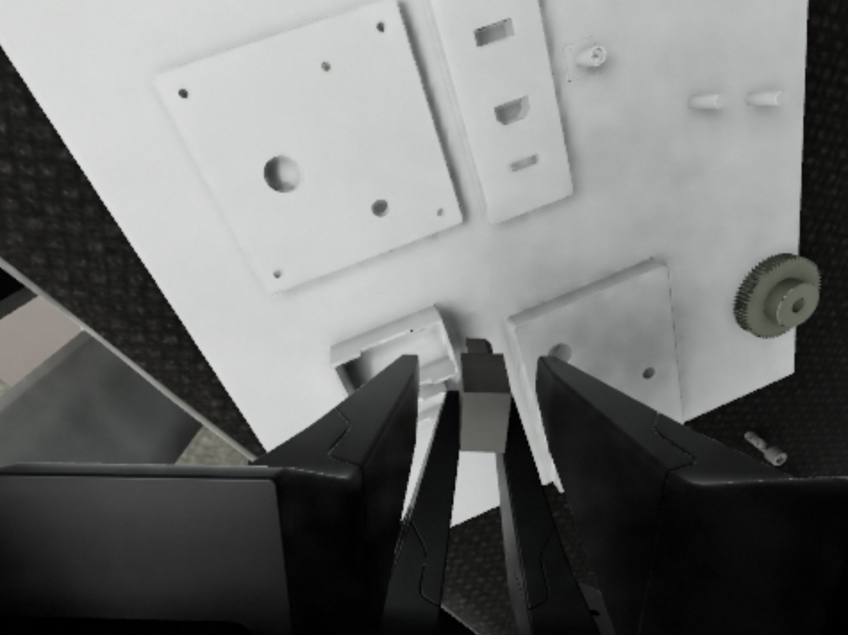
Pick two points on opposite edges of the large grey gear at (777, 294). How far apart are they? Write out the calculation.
Physical size ≈ 5.0 cm
Edge pixels: (755, 265), (799, 324)
Size in pixels = √((799 − 755)² + (324 − 265)²) = 74 px
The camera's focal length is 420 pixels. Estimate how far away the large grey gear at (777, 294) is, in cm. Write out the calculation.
Distance = focal length × physical size ÷ size in pixels = 420 × 5.0 ÷ 74 = 28.4 cm
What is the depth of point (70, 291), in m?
0.211
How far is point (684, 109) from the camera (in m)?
0.240
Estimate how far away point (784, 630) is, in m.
0.038
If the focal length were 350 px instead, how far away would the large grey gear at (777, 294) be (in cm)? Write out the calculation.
Distance = focal length × physical size ÷ size in pixels = 350 × 5.0 ÷ 74 = 23.6 cm
